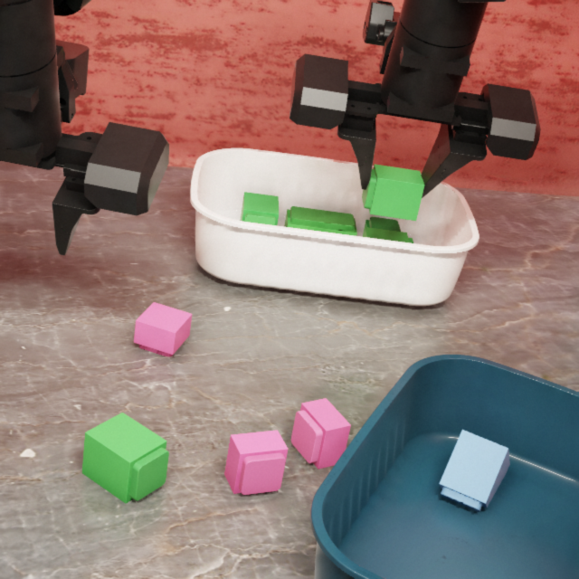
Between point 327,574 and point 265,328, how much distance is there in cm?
31.7

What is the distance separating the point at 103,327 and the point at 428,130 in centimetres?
49.6

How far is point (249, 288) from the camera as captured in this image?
2.975ft

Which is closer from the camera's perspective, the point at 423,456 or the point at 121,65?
the point at 423,456

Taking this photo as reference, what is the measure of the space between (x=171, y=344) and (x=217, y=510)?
0.166 metres

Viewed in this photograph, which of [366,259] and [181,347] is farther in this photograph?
[366,259]

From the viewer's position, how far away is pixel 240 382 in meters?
0.783

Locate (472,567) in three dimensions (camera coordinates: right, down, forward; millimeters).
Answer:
(109, 165, 645)

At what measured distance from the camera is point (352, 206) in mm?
1020

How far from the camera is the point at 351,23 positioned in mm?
1091

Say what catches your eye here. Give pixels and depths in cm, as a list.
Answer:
- pink toy brick (173,326): 79.0 cm
- green toy brick (396,198): 86.5 cm

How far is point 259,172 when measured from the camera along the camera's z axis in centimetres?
100.3

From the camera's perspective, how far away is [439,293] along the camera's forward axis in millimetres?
909

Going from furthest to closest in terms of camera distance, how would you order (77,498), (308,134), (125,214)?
(308,134) > (125,214) > (77,498)

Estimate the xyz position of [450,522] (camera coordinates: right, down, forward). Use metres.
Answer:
(0.101, 0.146, 0.678)

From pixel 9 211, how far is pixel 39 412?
0.988ft

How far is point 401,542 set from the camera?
65.5 centimetres

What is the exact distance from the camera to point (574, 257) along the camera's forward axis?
3.483 feet
